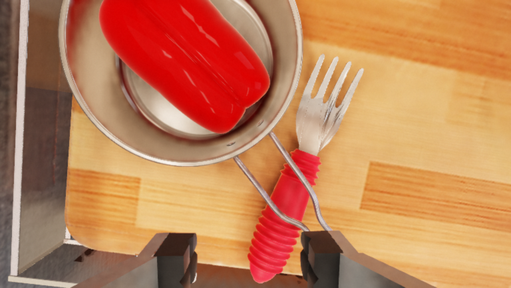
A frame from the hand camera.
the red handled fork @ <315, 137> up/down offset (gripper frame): 4.2 centimetres up
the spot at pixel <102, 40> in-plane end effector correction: 7.2 centimetres to the left and 9.1 centimetres up
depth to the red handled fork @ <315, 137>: 12.4 centimetres
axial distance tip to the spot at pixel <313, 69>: 4.0 centimetres
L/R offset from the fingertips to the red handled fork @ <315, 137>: 3.9 centimetres to the right
